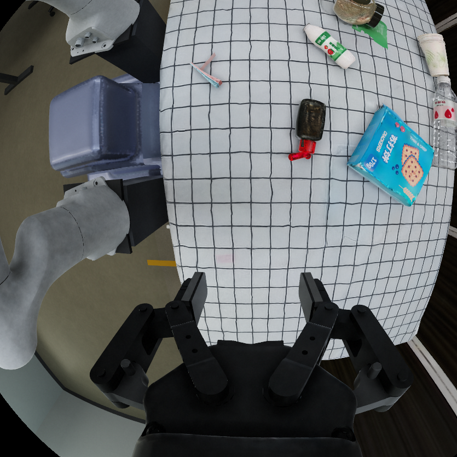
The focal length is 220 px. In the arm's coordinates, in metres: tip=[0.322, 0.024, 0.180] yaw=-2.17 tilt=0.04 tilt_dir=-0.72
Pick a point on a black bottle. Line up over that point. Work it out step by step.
Black bottle: at (306, 122)
Spot straight below the gripper: (254, 207)
Gap right in the image ≈ 0.091 m
Gap up in the image ≈ 0.157 m
Image right, in the arm's axes = (cos(yaw), sin(yaw)) = (cos(-2.17), sin(-2.17)) = (-0.564, -0.826)
Image up, in the arm's axes = (-sin(yaw), cos(yaw)) = (0.826, -0.564)
Move = gap right × image right + gap up × image up = 0.091 × (-0.564, -0.826) + 0.157 × (0.826, -0.564) = (0.078, -0.164) m
Goal = tip + move = (0.322, 0.024) + (0.078, -0.164) = (0.400, -0.140) m
Distance to move = √(0.078² + (-0.164)²) = 0.182 m
Lined up already (within 0.02 m)? 0.182 ≥ 0.02, so no
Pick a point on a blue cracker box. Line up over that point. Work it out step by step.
Blue cracker box: at (381, 144)
Spot straight below the gripper: (254, 207)
Gap right in the image ≈ 0.233 m
Gap up in the image ≈ 0.127 m
Image right, in the arm's axes = (cos(yaw), sin(yaw)) = (cos(-2.17), sin(-2.17)) = (-0.564, -0.826)
Image up, in the arm's axes = (-sin(yaw), cos(yaw)) = (0.826, -0.564)
Move = gap right × image right + gap up × image up = 0.233 × (-0.564, -0.826) + 0.127 × (0.826, -0.564) = (-0.027, -0.264) m
Goal = tip + move = (0.322, 0.024) + (-0.027, -0.264) = (0.295, -0.240) m
Distance to move = √((-0.027)² + (-0.264)²) = 0.265 m
Lined up already (within 0.02 m)? 0.265 ≥ 0.02, so no
